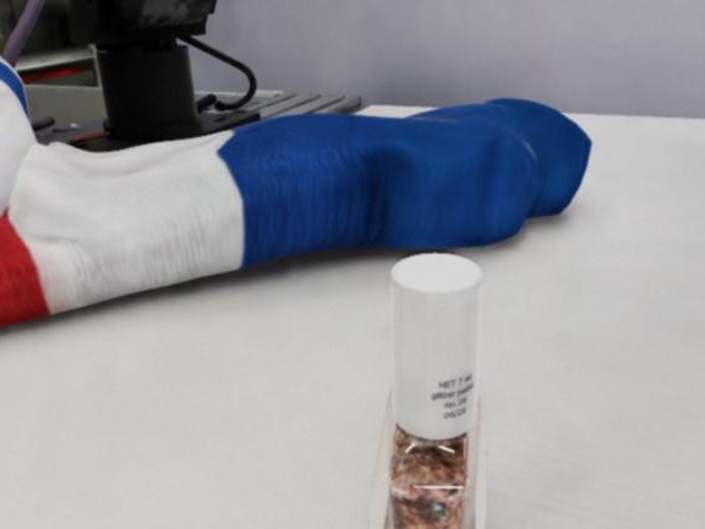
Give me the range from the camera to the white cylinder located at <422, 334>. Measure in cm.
Roughly 11.1 cm from the viewpoint.
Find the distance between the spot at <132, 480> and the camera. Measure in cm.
Approximately 16.3 cm.
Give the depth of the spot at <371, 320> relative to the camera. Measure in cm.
That's 23.9 cm.
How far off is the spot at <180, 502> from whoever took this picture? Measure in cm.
The spot at <180, 502> sits about 15.6 cm away.
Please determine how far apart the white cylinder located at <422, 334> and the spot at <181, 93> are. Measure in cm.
Looks like 38.5 cm.
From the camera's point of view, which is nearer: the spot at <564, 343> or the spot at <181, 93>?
That's the spot at <564, 343>.
